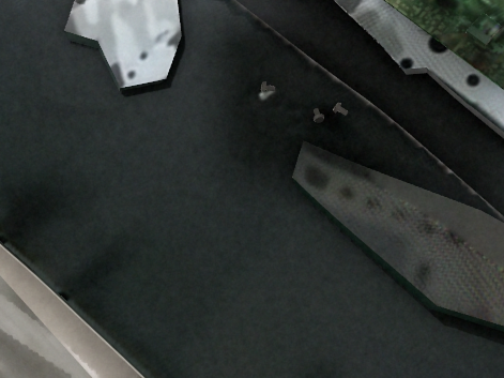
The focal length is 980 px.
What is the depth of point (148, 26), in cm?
52.3
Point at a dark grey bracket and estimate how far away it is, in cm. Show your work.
Location: (466, 243)
Edge pixels: (409, 291), (446, 197)
Size in pixels = √((446 - 409)² + (291 - 197)²) = 101 px
True size ≈ 4.8 cm
Depth = focal length × true size / size in pixels = 980 × 4.8 / 101 = 46.6 cm
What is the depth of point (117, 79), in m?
0.518
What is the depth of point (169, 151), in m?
0.507
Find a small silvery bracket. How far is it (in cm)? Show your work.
Location: (130, 35)
Edge pixels: (71, 7), (177, 46)
Size in pixels = √((177 - 71)² + (46 - 7)²) = 113 px
True size ≈ 6.3 cm
Depth = focal length × true size / size in pixels = 980 × 6.3 / 113 = 54.6 cm
